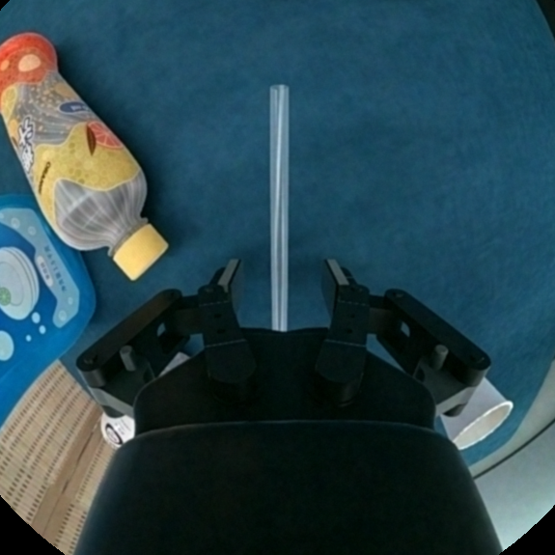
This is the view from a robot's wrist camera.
Checking the spot at (143, 149) against the orange drink bottle at (96, 190), the one with less depth is the orange drink bottle at (96, 190).
The spot at (357, 226) sits 164 millimetres from the camera.
The camera depth at the spot at (330, 53) is 115 millimetres.
Of the spot at (74, 136) and the spot at (305, 141), the camera is farther from the spot at (305, 141).
The photo places the clear straw at (281, 170) at a depth of 140 millimetres.
When the spot at (438, 248) and the spot at (97, 378) are compared by distance to the camera, the closer is the spot at (97, 378).
Measured point to point, the spot at (305, 141) and the spot at (438, 248) are 128 millimetres apart.
The Euclidean distance from the orange drink bottle at (96, 190) to the clear straw at (281, 170) measures 103 millimetres.
